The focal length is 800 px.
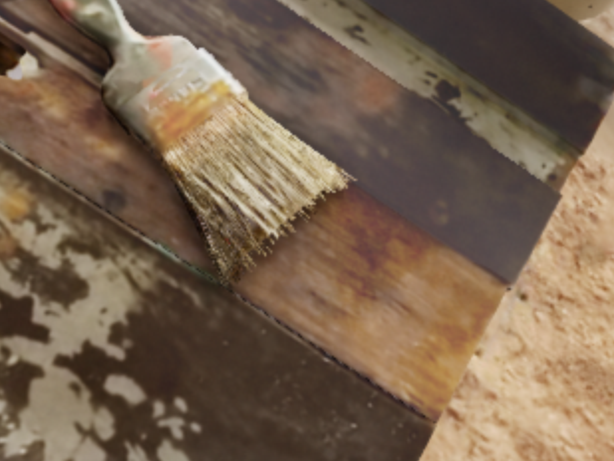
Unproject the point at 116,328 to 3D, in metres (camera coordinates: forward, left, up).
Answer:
(0.354, 0.079, -0.040)

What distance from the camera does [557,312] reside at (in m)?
1.380

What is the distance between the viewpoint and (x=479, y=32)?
1.355ft

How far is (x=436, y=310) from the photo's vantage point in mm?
377

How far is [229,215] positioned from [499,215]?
134 millimetres

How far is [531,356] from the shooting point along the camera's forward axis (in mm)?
1358

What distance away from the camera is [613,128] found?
1.478 meters

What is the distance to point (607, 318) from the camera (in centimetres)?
139.2

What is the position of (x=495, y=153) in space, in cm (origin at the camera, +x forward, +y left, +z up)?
(39.9, -9.7, 3.9)

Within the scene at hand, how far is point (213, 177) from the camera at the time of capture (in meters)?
0.359

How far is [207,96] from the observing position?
368mm
